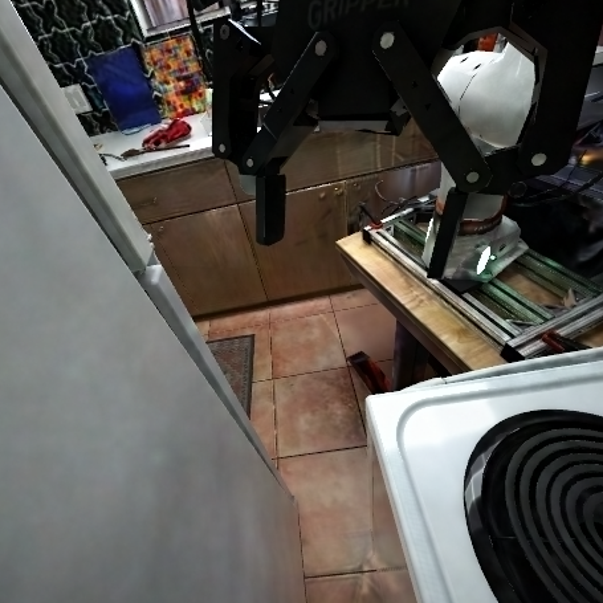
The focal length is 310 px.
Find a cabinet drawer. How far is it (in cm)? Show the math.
Position in the image: (195, 182)
Edge pixels: (170, 168), (181, 214)
Size in pixels = √((181 - 170)² + (214 - 168)²) = 47 px
True size ≈ 19.2 cm
Distance from the camera = focal length · true size / size in pixels = 310 · 19.2 / 47 = 126.6 cm
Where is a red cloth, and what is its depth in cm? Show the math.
Position in the image: (182, 130)
Edge pixels: (141, 146), (188, 122)
Size in pixels = √((188 - 141)² + (146 - 122)²) = 53 px
True size ≈ 21.4 cm
Distance from the camera = focal length · true size / size in pixels = 310 · 21.4 / 53 = 125.2 cm
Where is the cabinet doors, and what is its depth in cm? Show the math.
Position in the image: (215, 284)
Edge pixels: (176, 272), (251, 249)
Size in pixels = √((251 - 176)² + (272 - 249)²) = 78 px
True size ≈ 40.3 cm
Distance from the camera = focal length · true size / size in pixels = 310 · 40.3 / 78 = 160.2 cm
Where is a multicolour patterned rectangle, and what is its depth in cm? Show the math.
Position in the image: (180, 76)
Edge pixels: (157, 84), (202, 71)
Size in pixels = √((202 - 157)² + (84 - 71)²) = 47 px
True size ≈ 22.9 cm
Distance from the camera = focal length · true size / size in pixels = 310 · 22.9 / 47 = 151.0 cm
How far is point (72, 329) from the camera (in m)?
0.225
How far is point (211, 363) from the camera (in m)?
0.497
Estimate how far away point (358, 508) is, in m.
1.050
